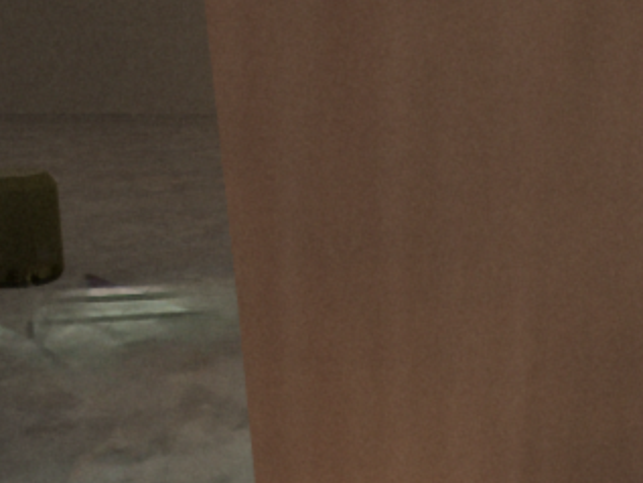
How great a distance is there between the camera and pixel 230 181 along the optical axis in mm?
81

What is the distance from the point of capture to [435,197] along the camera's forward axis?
8.1 centimetres

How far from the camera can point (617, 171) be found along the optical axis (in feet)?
0.261

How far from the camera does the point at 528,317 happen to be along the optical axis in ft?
0.273

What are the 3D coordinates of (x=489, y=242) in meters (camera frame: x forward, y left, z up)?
(0.082, -0.016, 0.000)

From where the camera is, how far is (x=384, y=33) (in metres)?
0.078

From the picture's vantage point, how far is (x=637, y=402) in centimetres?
8.5

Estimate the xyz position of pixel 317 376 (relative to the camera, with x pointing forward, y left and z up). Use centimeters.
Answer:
(8.5, 0.0, -1.3)

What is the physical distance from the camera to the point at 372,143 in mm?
80

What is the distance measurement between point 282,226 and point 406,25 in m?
0.021

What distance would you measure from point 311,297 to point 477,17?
30 millimetres

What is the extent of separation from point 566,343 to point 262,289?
0.029 meters

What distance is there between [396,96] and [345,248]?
15mm

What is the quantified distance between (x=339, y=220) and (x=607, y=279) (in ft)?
0.084

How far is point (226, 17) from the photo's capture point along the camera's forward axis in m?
0.078

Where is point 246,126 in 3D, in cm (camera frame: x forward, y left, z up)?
(8.0, 0.7, 1.0)

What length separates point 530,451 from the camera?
0.283ft
